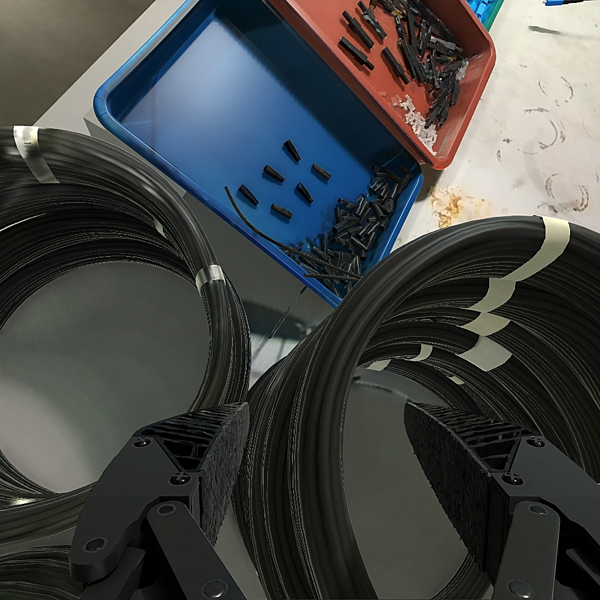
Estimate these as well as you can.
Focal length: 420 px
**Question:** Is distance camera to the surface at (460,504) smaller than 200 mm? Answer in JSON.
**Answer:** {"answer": true}

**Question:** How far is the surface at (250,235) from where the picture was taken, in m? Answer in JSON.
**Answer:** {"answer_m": 0.39}

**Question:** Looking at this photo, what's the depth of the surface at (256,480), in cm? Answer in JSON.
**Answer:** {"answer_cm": 23}

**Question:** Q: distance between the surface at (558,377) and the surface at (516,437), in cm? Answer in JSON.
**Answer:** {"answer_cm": 21}

